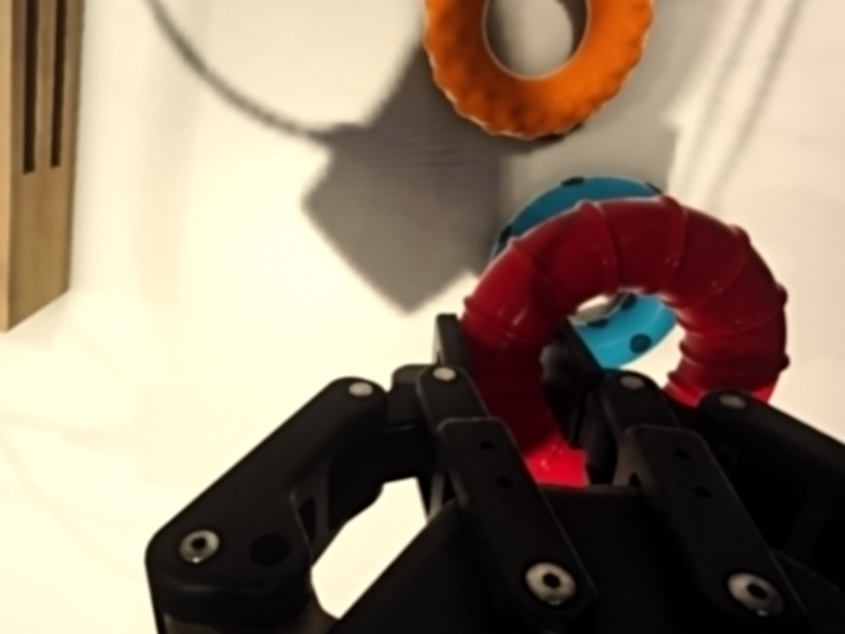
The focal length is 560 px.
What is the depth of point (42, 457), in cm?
29.7
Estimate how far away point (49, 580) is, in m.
0.33
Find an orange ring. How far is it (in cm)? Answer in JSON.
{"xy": [616, 27], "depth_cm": 21.2}
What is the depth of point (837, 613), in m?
0.07
